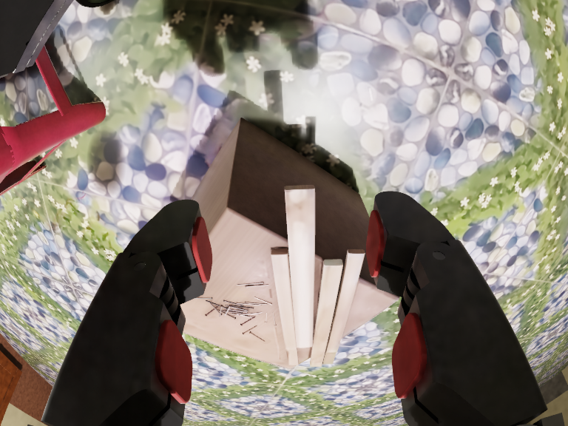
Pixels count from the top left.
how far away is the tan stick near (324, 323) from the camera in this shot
approx. 31.7 centimeters
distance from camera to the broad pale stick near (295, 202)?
approx. 22.3 centimeters
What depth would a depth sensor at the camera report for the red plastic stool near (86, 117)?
approx. 37.0 centimeters
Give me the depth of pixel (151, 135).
approx. 44.9 centimeters
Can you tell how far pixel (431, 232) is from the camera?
approx. 12.5 centimeters
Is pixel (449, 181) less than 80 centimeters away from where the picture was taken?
yes
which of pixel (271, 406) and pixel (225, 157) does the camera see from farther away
pixel (271, 406)
